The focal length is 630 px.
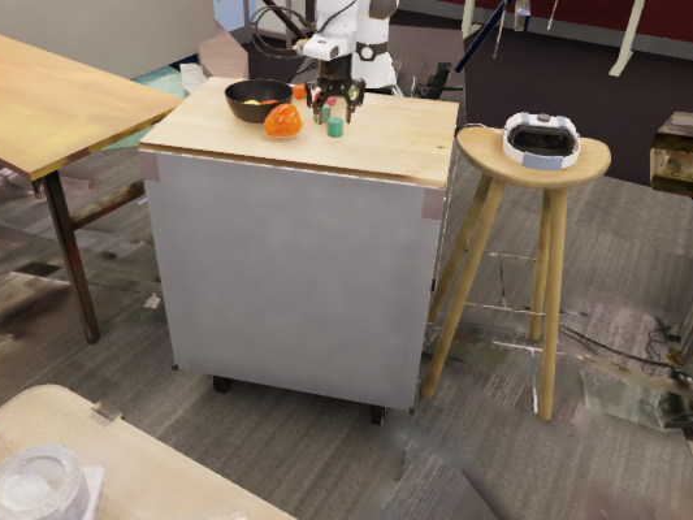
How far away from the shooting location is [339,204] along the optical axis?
56.11 inches

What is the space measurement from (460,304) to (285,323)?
544 mm

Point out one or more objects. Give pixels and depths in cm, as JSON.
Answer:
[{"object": "wooden stool", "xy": [472, 143], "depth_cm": 172.3}, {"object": "headset", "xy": [533, 134], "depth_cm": 169.1}, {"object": "fruit", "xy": [291, 125], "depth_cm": 144.1}]

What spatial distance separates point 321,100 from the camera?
1446 mm

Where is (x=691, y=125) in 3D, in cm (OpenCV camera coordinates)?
(101.5, -39.6, 186.4)

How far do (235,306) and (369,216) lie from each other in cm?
47.9

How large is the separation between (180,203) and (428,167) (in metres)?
0.600

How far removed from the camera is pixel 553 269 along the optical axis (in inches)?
69.85

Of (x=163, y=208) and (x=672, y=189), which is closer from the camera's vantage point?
(x=163, y=208)

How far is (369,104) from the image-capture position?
167.1 centimetres

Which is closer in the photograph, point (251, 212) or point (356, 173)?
point (356, 173)

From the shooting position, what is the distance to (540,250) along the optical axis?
2028 mm

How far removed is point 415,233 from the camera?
142.9 cm

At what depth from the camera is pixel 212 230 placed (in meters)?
1.541

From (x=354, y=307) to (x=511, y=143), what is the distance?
61.5 centimetres

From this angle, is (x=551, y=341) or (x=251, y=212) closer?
(x=251, y=212)

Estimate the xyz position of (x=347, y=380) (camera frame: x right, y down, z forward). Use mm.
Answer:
(3, 335, 1747)

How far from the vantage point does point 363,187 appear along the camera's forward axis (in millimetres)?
1388
